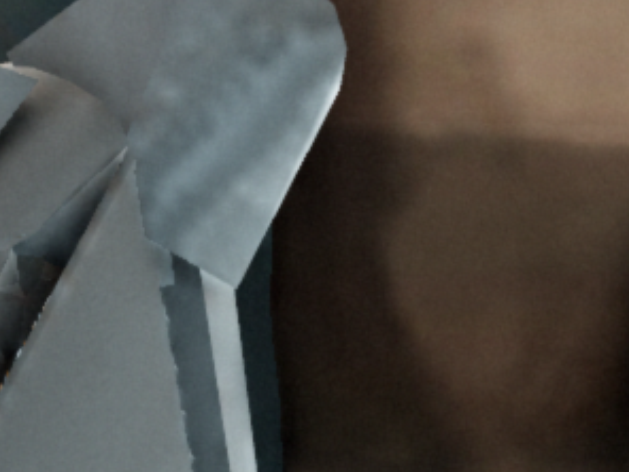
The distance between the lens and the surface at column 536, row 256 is 8.7 centimetres.
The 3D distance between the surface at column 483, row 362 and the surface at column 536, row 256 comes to 0.7 centimetres.
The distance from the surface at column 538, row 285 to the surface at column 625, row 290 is 0.5 centimetres.
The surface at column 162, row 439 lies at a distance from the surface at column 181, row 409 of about 0.3 centimetres.
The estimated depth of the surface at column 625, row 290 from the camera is 8.8 centimetres.
